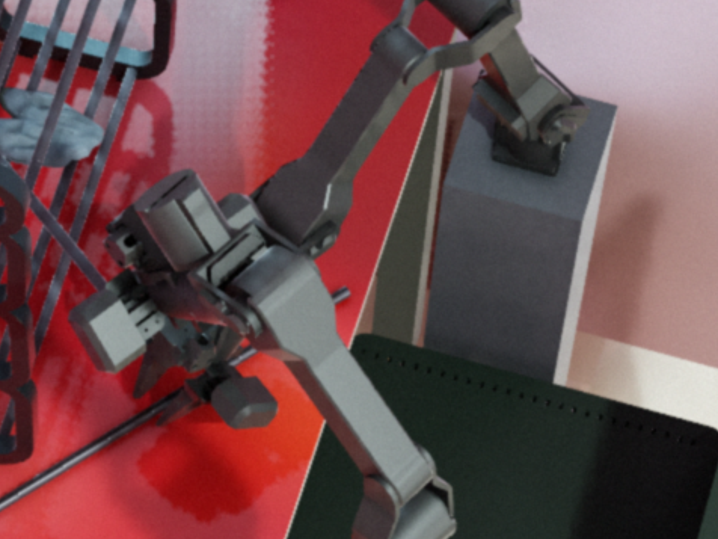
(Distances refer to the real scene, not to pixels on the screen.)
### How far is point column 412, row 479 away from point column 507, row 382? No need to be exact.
3 feet.

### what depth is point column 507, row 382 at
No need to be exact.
14 feet.

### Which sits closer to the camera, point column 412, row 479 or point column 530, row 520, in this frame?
Point column 412, row 479.

